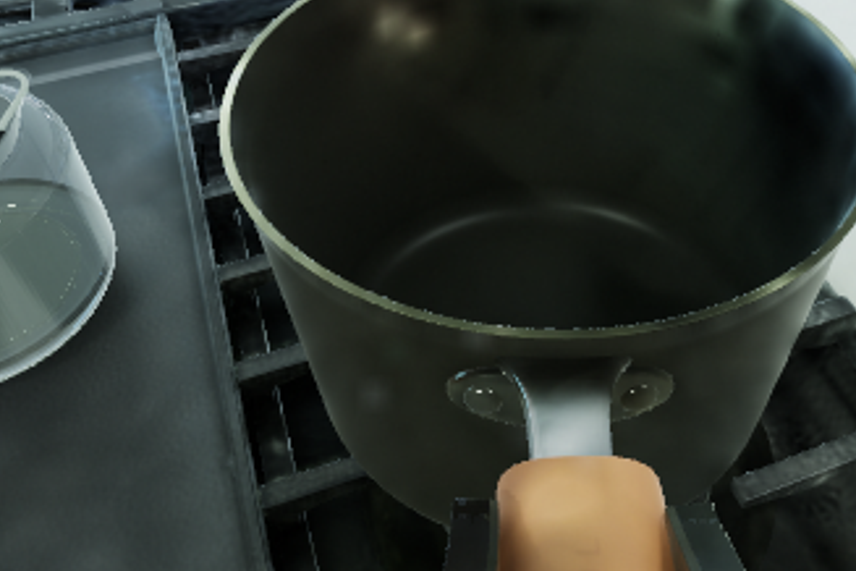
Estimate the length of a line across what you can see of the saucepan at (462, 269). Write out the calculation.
Physical size ~ 14.1 cm
Endpoints: (230, 185), (774, 382)
Size in pixels = sqrt((774 - 230)**2 + (382 - 185)**2) = 579 px
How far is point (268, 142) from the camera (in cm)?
27.0
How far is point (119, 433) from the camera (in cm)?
37.5
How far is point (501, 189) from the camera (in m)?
0.37
